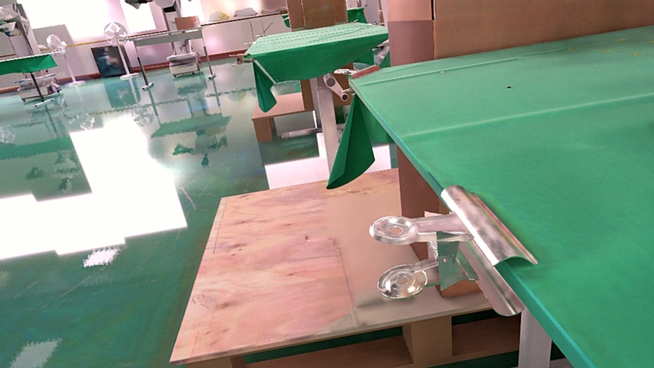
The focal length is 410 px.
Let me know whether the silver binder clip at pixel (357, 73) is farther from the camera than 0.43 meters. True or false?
True.
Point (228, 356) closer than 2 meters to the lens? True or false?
True.
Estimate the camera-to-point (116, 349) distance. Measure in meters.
1.14 meters.
